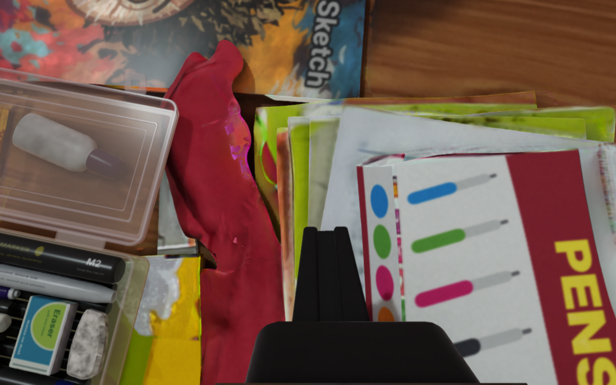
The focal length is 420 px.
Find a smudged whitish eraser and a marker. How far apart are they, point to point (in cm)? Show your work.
Smudged whitish eraser: at (96, 336), depth ≈ 21.6 cm
Marker: at (58, 286), depth ≈ 21.9 cm
Offset in the image plane ≈ 3.3 cm
Depth offset = 21.9 - 21.6 = 0.3 cm
Distance = √(offset in the image plane² + depth offset²) = √(3.3² + 0.3²) = 3.3 cm
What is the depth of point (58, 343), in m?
0.214
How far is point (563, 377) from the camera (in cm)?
15.7
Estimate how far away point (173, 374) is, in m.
0.230
